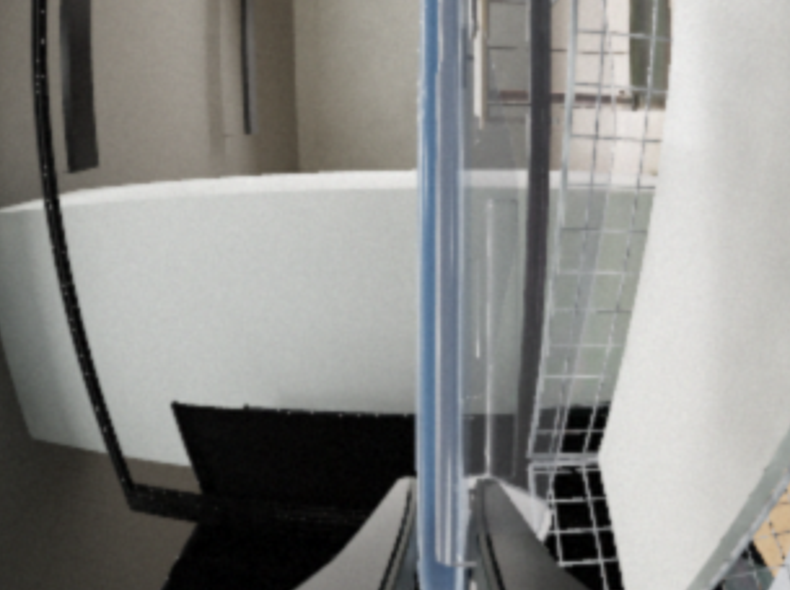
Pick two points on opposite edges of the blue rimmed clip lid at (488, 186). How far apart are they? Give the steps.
True size ≈ 2.8 cm
Edge pixels: (417, 186), (611, 186)
Apparent size = 611 - 417 = 194 px
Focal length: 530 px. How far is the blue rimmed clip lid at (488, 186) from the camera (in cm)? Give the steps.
Distance = focal length · true size / apparent size = 530 · 2.8 / 194 = 7.6 cm
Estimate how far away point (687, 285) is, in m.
0.213
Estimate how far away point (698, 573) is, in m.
0.176
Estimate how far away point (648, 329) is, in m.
0.261
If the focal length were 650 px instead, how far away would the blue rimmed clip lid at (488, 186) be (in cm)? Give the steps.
Distance = focal length · true size / apparent size = 650 · 2.8 / 194 = 9.4 cm
